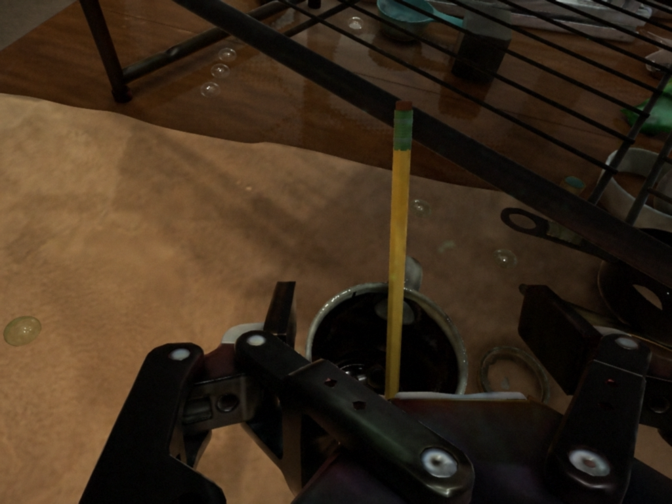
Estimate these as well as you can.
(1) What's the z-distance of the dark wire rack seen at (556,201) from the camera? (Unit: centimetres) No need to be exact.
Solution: About 18 centimetres
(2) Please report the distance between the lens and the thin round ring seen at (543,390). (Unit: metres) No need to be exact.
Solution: About 0.27 metres
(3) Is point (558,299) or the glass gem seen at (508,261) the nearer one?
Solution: Point (558,299)
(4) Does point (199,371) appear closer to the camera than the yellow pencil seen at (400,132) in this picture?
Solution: Yes
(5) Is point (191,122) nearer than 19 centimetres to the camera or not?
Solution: No
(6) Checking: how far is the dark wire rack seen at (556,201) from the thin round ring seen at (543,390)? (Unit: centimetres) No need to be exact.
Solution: About 15 centimetres
